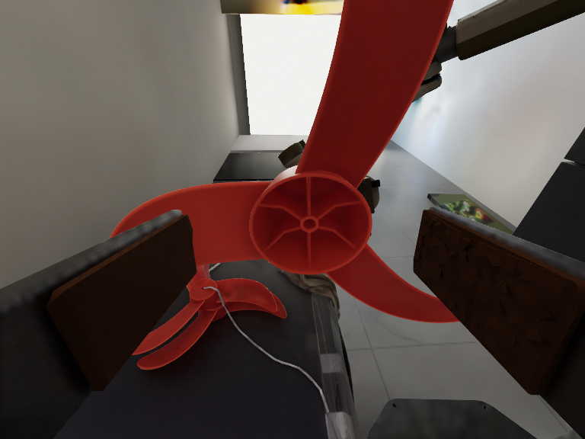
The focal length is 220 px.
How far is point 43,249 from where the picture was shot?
1.149 metres

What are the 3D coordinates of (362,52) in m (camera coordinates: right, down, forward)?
(0.032, -0.078, 0.105)

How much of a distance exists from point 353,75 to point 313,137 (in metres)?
0.034

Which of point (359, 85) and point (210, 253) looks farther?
point (210, 253)

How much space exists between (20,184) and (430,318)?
65.06 inches

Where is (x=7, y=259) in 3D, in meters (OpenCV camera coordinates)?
(-1.276, 0.179, 1.009)

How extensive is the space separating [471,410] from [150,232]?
1279 millimetres

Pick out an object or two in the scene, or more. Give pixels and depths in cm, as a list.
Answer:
- red fan blade (341, 147): 13.0 cm

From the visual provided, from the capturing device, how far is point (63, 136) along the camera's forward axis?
1240 millimetres

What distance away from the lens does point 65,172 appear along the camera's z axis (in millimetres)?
1256

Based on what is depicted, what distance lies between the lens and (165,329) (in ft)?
1.602

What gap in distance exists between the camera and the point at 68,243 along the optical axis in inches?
50.24

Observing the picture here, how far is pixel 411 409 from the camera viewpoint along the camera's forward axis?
0.848 metres

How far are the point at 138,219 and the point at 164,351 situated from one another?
0.456 metres

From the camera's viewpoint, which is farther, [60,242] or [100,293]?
[60,242]

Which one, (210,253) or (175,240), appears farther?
(210,253)

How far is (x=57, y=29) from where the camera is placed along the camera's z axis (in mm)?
1197

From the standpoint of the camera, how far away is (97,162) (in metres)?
1.458
